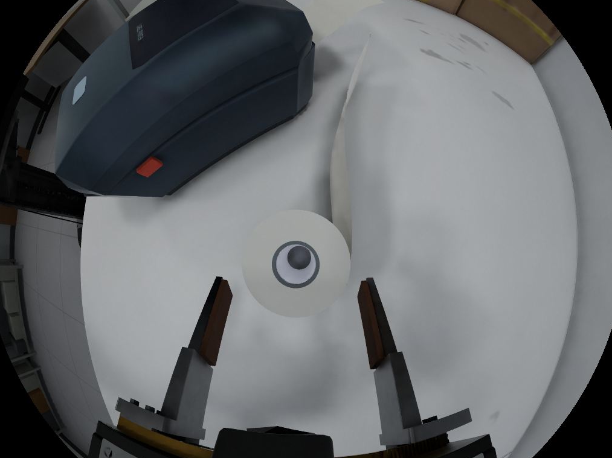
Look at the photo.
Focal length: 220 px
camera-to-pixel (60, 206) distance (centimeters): 45
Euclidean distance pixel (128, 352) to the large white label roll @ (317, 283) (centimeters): 28
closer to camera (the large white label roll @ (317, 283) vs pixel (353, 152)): large white label roll @ (317, 283)
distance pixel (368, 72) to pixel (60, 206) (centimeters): 101
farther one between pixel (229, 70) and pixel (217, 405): pixel (217, 405)
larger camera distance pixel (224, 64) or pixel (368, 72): pixel (368, 72)
